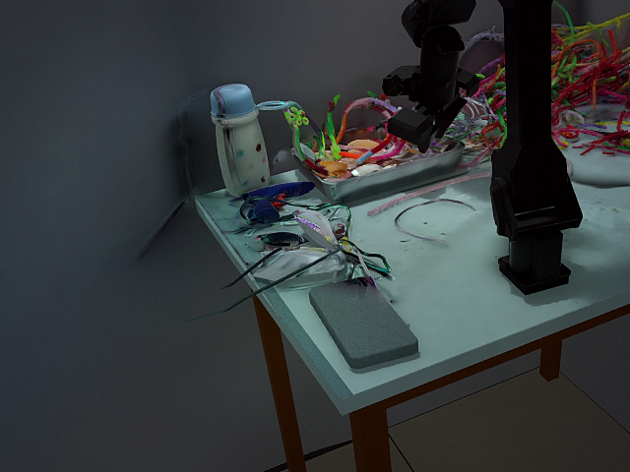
In this photo, of the white bottle at (247, 138) and the grey rectangular block at (358, 331), the one closer to the camera is the grey rectangular block.
Of the spot at (551, 171) and the dark looped cord at (316, 208), nearest the camera position is the spot at (551, 171).
Looking at the spot at (409, 341) and the metal tray at (380, 178), what sits nearer the lens is the spot at (409, 341).
The distance from the camera to the spot at (628, 116) comes out to 119.0 centimeters.
Of the spot at (541, 43) and the spot at (573, 104), the one nearer the lens is the spot at (541, 43).
A straight line from the white bottle at (247, 138) to the dark looped cord at (316, 208) would be 17.3 centimeters long.
The distance of the grey rectangular block at (358, 331) from the metal tray at (380, 178) is about 37.7 centimeters.
